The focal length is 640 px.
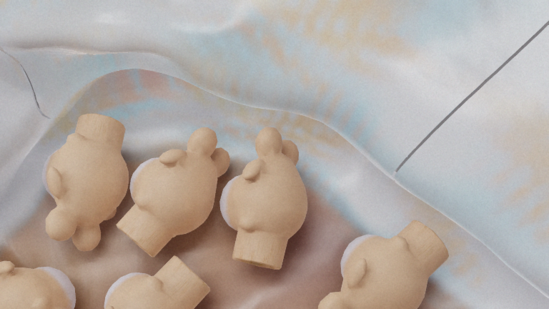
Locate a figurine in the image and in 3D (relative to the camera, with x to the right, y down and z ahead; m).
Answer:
(88, 185), at (-0.062, 0.010, 0.212)

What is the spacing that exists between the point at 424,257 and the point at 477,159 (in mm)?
37

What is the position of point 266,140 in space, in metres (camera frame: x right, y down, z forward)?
(-0.003, -0.005, 0.212)

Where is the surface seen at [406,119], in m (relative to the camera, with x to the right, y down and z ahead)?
(0.040, -0.011, 0.196)

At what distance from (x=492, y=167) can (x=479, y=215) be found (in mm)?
15

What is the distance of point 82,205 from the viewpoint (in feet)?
0.700

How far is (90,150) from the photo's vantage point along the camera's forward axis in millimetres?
215

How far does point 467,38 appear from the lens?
0.636 ft

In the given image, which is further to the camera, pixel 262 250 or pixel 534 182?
pixel 262 250

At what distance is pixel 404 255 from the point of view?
0.651 ft

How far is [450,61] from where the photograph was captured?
0.636 feet

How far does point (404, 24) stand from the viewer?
0.652 ft

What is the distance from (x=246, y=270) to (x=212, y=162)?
4.0 centimetres

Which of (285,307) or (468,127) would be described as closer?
(468,127)

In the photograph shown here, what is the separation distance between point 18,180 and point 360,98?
0.423ft

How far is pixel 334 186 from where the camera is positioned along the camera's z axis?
0.766 ft

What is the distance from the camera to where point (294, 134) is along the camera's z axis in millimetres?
243
